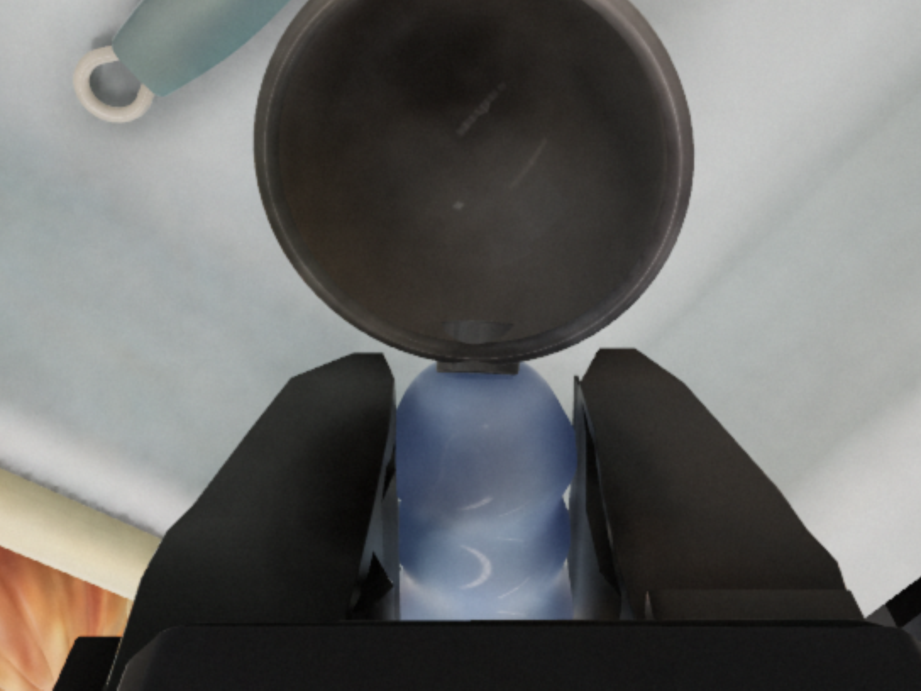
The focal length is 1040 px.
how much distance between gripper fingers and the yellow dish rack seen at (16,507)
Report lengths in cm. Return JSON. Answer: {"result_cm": 6.9}
